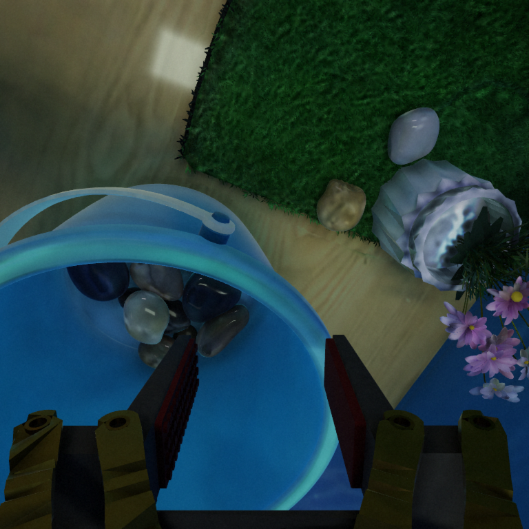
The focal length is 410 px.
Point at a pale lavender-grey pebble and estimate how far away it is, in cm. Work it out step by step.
Position in the image: (419, 137)
Endpoints: (413, 109), (413, 161)
Span in pixels = 161 - 109 = 52 px
True span ≈ 3.9 cm
Depth = focal length · true span / span in pixels = 410 · 3.9 / 52 = 30.8 cm
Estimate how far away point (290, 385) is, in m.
0.280
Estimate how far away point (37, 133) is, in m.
0.303
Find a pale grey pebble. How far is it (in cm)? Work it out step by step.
Position in the image: (148, 306)
Endpoints: (123, 317), (169, 317)
Span in pixels = 169 - 123 = 46 px
True span ≈ 3.6 cm
Depth = focal length · true span / span in pixels = 410 · 3.6 / 46 = 32.1 cm
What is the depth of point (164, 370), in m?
0.138
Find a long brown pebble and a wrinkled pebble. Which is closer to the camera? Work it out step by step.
Long brown pebble: at (211, 330), depth ≈ 36.2 cm
Wrinkled pebble: at (346, 204), depth ≈ 32.7 cm
Comparison: 32.7 < 36.2
Closer to the camera: wrinkled pebble
